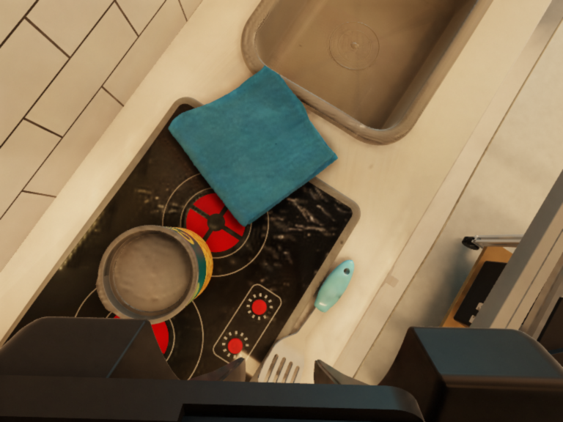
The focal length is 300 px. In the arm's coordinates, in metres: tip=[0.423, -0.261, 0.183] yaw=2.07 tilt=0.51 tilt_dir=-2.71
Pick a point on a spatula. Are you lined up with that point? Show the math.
Spatula: pixel (293, 351)
Where the gripper would land: (276, 313)
Error right in the image ~ 0.015 m
Error up in the image ~ -0.031 m
Image right, in the arm's axes = (cos(yaw), sin(yaw)) = (cos(2.07), sin(2.07)) = (-0.479, 0.878)
Image up, in the arm's axes = (-sin(yaw), cos(yaw)) = (-0.878, -0.479)
Move = error right * image right + error up * image up = 0.015 * (-0.479, 0.878) + (-0.031) * (-0.878, -0.479) = (0.020, 0.028) m
Goal = tip + move = (0.423, -0.261) + (0.020, 0.028) = (0.443, -0.233) m
Distance to move = sqrt(0.020**2 + 0.028**2) = 0.034 m
Lined up (within 0.02 m)? 0.034 >= 0.02, so no
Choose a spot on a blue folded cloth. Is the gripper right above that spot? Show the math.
Blue folded cloth: pixel (233, 148)
Where the gripper would land: (276, 313)
Error right in the image ~ -0.041 m
Error up in the image ~ 0.138 m
Image right, in the arm's axes = (cos(yaw), sin(yaw)) = (cos(2.07), sin(2.07)) = (-0.479, 0.878)
Image up, in the arm's axes = (-sin(yaw), cos(yaw)) = (-0.878, -0.479)
Move = error right * image right + error up * image up = -0.041 * (-0.479, 0.878) + 0.138 * (-0.878, -0.479) = (-0.102, -0.102) m
Goal = tip + move = (0.423, -0.261) + (-0.102, -0.102) = (0.321, -0.363) m
Distance to move = sqrt((-0.102)**2 + (-0.102)**2) = 0.144 m
Lined up (within 0.02 m)? 0.144 >= 0.02, so no
